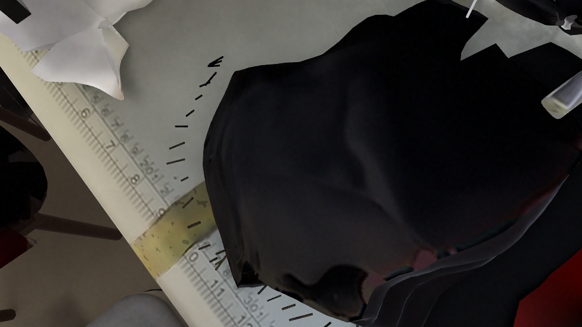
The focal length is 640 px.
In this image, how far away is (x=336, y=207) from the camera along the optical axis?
266 mm

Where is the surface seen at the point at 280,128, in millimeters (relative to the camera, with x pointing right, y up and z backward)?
(-5, 15, -282)

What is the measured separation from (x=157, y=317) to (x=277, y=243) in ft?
1.888

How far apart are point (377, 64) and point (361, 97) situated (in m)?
0.021

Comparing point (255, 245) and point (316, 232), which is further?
point (255, 245)

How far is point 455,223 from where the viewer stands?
0.877 feet

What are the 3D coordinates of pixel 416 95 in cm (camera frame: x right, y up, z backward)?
(5.5, 3.0, -28.1)

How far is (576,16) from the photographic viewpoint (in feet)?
1.019

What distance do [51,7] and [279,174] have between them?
0.173 metres

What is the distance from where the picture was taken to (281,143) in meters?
0.276

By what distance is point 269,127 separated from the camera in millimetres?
286

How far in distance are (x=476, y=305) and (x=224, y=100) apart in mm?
174

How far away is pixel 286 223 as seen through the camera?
27.5cm

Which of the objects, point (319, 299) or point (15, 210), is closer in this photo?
point (319, 299)

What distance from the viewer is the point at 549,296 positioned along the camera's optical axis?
0.322 m

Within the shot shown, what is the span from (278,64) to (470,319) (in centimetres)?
16.5

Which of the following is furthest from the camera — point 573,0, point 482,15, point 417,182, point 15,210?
point 15,210

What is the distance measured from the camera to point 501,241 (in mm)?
279

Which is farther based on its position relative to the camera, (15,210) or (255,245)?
(15,210)

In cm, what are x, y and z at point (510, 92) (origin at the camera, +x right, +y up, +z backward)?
(10.4, 3.3, -30.2)

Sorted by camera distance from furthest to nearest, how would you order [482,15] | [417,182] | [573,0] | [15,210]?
1. [15,210]
2. [482,15]
3. [573,0]
4. [417,182]

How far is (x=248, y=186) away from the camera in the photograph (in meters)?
0.290

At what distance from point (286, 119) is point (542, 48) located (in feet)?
0.574
